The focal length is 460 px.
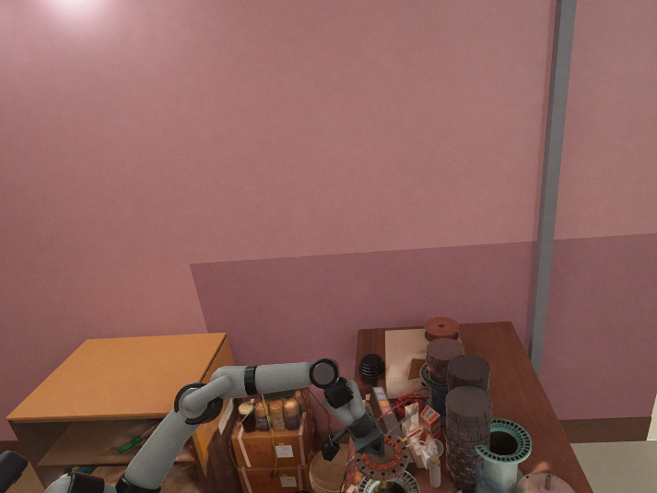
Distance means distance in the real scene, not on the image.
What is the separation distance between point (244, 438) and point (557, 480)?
4.656ft

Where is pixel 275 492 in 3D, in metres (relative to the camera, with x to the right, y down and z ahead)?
(-0.260, 1.270, 2.235)

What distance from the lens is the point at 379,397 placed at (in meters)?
1.621

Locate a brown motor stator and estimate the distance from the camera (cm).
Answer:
(389, 463), 102.6 cm

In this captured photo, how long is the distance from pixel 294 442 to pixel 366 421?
1.278 meters

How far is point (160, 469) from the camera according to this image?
949 millimetres

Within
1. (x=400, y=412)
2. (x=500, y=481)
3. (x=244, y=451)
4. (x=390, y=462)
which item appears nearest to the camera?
(x=390, y=462)

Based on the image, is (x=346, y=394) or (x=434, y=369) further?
(x=434, y=369)

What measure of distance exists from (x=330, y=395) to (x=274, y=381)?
12.6cm

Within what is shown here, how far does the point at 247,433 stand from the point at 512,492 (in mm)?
1305

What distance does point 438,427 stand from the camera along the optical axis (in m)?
1.465

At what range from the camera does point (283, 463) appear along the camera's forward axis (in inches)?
85.60

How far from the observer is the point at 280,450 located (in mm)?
2140

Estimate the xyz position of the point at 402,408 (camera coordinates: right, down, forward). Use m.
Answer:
(0.266, 0.606, 1.584)

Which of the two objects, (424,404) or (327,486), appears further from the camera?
(327,486)

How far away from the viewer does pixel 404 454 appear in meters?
1.055

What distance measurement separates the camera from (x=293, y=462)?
2.164 meters

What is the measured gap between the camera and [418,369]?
1.696 metres
